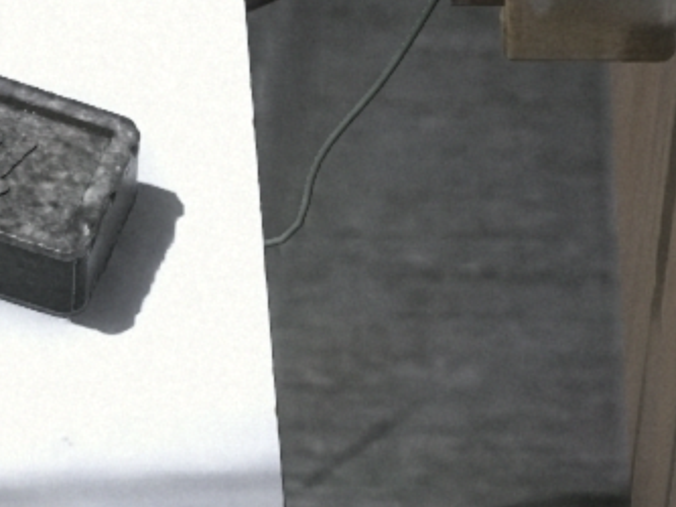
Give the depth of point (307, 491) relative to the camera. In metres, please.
2.19 m.
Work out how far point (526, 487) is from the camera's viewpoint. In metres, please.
2.20 m.
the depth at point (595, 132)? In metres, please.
2.31 m.
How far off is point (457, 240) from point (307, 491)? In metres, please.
0.16 m.
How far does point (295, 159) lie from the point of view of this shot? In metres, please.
2.30 m.
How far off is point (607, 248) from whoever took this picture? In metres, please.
2.27 m.
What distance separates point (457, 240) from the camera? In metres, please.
2.27 m.
